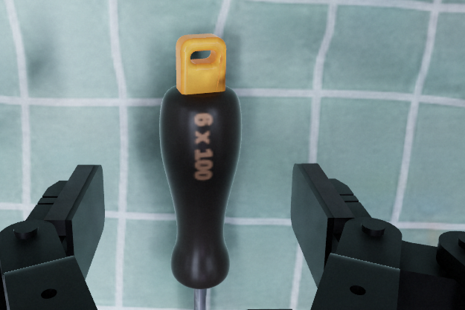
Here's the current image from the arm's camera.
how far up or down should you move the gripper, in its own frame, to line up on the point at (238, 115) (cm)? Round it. up by 2 cm
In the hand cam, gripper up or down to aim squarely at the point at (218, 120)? up
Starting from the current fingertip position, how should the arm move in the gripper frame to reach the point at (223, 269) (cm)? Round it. right by 1 cm, down by 5 cm, forward by 3 cm
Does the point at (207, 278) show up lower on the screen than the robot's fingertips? yes
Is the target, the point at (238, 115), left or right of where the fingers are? right
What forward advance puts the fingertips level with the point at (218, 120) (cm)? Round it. 2 cm
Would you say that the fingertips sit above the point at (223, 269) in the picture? yes
